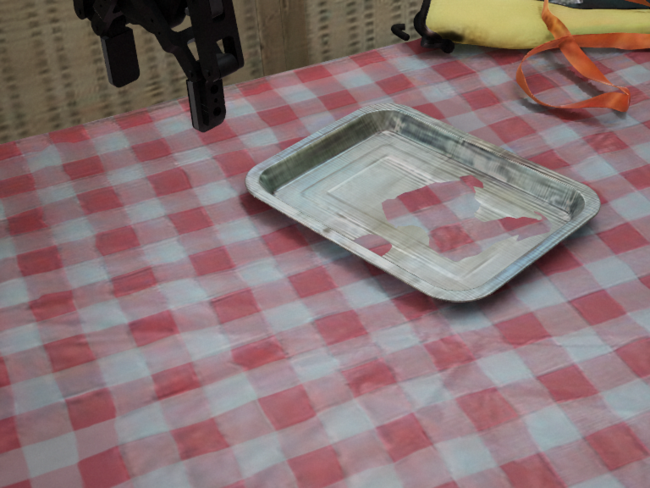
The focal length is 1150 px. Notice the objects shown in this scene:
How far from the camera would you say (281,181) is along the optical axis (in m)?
0.977

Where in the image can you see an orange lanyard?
[625, 42]

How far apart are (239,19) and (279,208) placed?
53.1cm

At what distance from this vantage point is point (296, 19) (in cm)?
141.2

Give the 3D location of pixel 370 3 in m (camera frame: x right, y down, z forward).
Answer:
(0.057, -0.303, 1.446)

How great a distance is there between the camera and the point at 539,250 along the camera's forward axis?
858mm

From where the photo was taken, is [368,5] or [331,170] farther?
[368,5]

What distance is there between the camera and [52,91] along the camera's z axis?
1.357 metres

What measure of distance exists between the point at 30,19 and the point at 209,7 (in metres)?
0.696

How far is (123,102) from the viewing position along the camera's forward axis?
1.395 meters

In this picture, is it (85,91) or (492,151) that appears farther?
(85,91)

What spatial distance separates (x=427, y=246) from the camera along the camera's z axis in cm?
89.8

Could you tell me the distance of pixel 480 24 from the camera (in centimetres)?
112.9

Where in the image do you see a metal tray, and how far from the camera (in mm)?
(353, 158), 1006 mm

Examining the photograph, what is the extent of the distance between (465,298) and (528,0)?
0.477 metres

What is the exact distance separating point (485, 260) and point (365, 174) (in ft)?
0.509

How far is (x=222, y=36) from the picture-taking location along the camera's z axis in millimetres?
684

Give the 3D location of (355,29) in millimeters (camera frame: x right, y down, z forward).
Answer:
(39, -273, 1457)

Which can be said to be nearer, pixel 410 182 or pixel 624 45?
pixel 410 182
